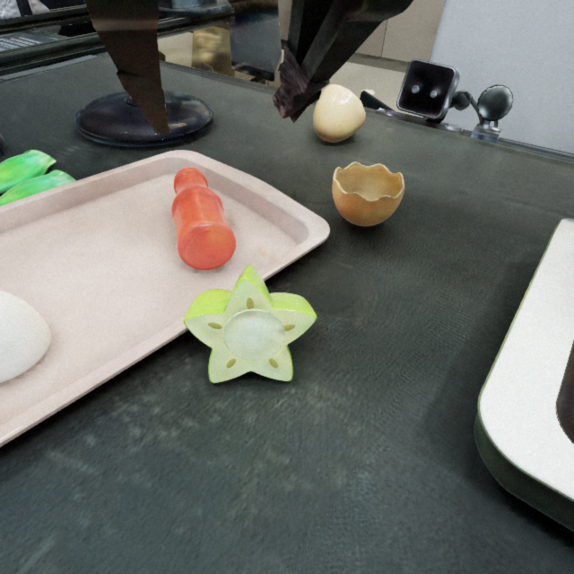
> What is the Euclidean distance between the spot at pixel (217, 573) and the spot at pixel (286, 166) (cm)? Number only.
26.8
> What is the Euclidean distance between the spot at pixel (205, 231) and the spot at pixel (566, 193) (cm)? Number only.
27.0
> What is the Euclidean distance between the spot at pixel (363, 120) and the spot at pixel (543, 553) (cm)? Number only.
31.0
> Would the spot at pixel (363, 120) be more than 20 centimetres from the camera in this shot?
yes
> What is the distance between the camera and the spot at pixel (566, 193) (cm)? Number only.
30.9
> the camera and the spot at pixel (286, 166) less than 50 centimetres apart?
yes
